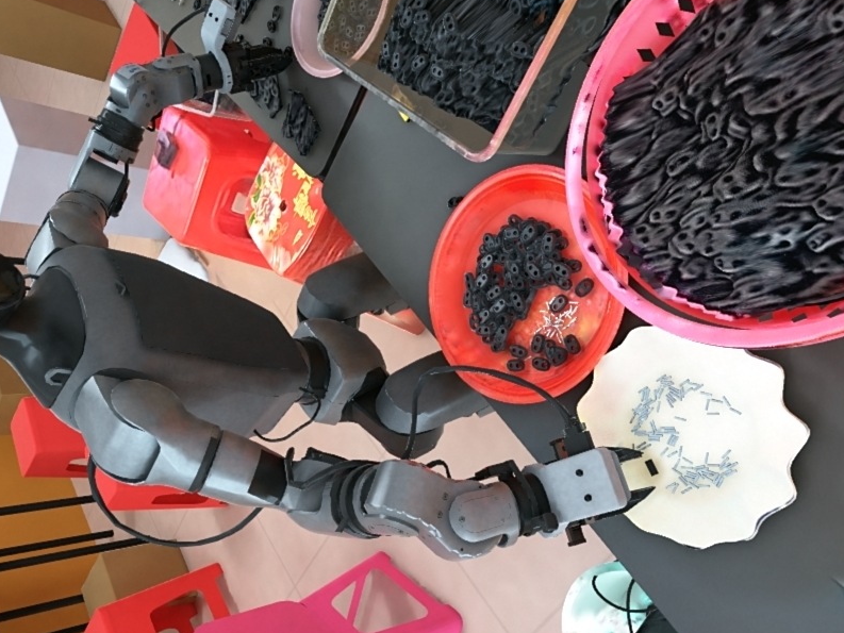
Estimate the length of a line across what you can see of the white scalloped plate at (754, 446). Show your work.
Actual size ≈ 18.6 cm
Opposite edges: (578, 414), (790, 466)
Size in pixels = √((790 − 578)² + (466 − 414)²) = 218 px
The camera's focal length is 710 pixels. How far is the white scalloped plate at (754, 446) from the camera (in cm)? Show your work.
Distance = focal length × actual size ÷ size in pixels = 710 × 18.6 ÷ 218 = 60.6 cm
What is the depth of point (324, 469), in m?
0.643
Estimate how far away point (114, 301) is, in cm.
70.9
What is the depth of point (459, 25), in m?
0.725
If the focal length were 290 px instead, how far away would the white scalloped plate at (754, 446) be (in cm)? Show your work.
Distance = focal length × actual size ÷ size in pixels = 290 × 18.6 ÷ 218 = 24.7 cm
